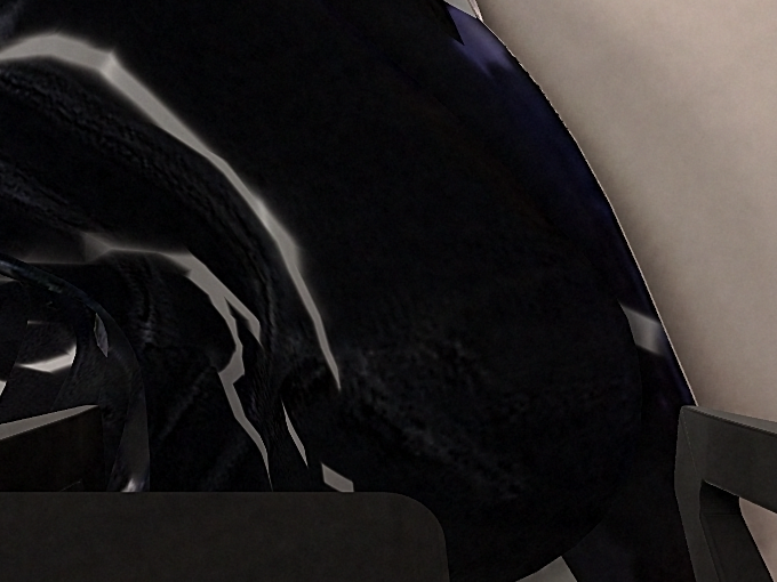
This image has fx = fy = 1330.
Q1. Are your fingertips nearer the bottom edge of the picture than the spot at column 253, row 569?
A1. No.

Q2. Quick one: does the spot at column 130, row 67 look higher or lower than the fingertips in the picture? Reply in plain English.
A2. The spot at column 130, row 67 is higher in the picture.

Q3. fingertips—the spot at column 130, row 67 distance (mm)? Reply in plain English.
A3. Straight-line range from the fingertips to the spot at column 130, row 67: 73 millimetres.

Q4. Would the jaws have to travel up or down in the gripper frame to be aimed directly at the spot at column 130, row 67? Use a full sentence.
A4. For pointing at the spot at column 130, row 67, the required vertical shift in the tool frame is up.

